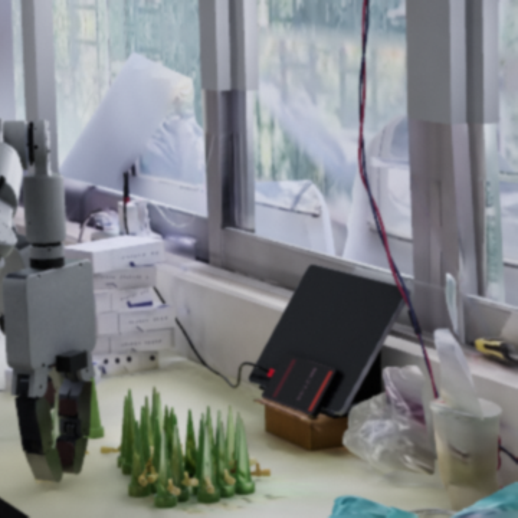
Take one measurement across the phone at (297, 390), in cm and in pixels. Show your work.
Real size ≈ 7.7 cm
Endpoints: (291, 408), (310, 359)
Size in pixels = √((310 - 291)² + (408 - 359)²) = 53 px
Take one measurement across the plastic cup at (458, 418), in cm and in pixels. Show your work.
Real size ≈ 8.6 cm
Endpoints: (433, 422), (502, 413)
Size in pixels = √((502 - 433)² + (422 - 413)²) = 70 px
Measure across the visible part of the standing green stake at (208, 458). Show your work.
Real size ≈ 10.0 cm
Endpoints: (208, 425), (208, 503)
Size in pixels = 503 - 425 = 78 px
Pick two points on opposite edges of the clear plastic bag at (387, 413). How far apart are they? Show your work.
Real size ≈ 14.1 cm
Endpoints: (386, 368), (389, 471)
Size in pixels = √((389 - 386)² + (471 - 368)²) = 103 px
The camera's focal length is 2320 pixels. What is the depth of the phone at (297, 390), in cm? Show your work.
Distance = focal length × real size / size in pixels = 2320 × 7.7 / 53 = 337.1 cm
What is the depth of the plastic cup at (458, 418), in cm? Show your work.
Distance = focal length × real size / size in pixels = 2320 × 8.6 / 70 = 285.0 cm
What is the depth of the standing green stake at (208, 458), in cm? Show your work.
Distance = focal length × real size / size in pixels = 2320 × 10.0 / 78 = 297.4 cm
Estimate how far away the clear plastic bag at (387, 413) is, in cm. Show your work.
Distance = focal length × real size / size in pixels = 2320 × 14.1 / 103 = 317.6 cm
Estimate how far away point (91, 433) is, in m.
3.373
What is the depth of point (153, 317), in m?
3.826
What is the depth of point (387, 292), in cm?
323.5
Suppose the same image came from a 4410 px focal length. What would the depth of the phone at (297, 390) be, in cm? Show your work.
Distance = focal length × real size / size in pixels = 4410 × 7.7 / 53 = 640.7 cm
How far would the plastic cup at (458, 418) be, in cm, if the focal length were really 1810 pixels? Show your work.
Distance = focal length × real size / size in pixels = 1810 × 8.6 / 70 = 222.4 cm
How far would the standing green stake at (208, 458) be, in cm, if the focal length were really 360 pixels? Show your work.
Distance = focal length × real size / size in pixels = 360 × 10.0 / 78 = 46.2 cm
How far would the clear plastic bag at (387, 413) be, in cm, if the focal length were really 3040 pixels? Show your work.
Distance = focal length × real size / size in pixels = 3040 × 14.1 / 103 = 416.2 cm
